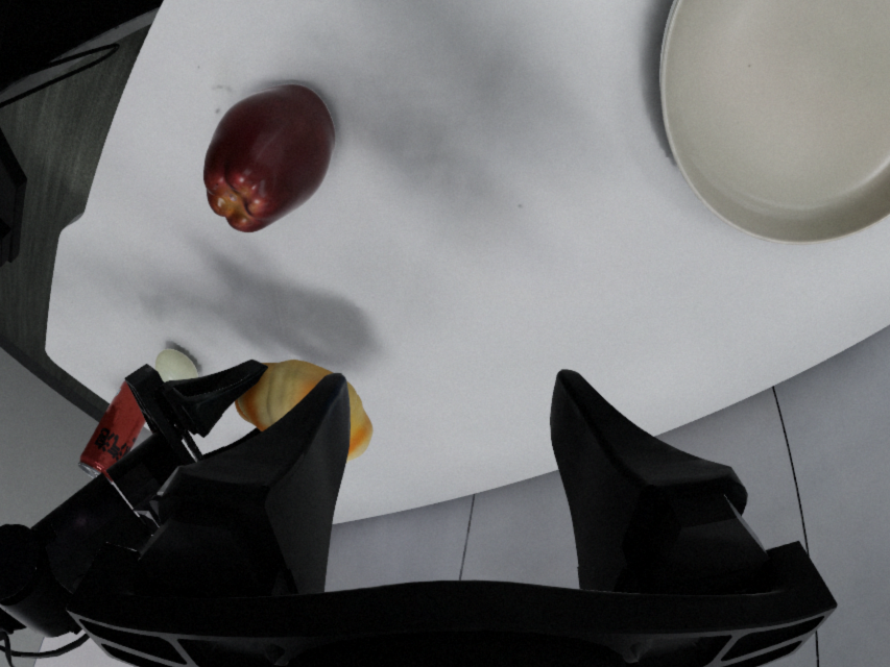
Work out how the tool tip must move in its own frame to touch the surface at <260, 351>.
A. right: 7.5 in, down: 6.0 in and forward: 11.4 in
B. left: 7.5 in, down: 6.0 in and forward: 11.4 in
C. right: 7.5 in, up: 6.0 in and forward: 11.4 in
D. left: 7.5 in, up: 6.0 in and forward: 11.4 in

B.

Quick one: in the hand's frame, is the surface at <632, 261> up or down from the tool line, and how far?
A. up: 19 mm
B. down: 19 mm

B.

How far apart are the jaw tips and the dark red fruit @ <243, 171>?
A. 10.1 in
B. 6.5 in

B.

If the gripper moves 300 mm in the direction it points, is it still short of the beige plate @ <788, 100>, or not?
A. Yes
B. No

B.

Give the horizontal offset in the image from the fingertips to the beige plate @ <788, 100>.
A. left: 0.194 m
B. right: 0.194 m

B.

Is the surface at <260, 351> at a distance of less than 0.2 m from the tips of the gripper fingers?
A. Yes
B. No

B.

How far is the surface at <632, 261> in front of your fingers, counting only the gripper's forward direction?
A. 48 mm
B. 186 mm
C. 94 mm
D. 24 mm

B.

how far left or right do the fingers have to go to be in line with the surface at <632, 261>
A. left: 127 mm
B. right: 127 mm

B.

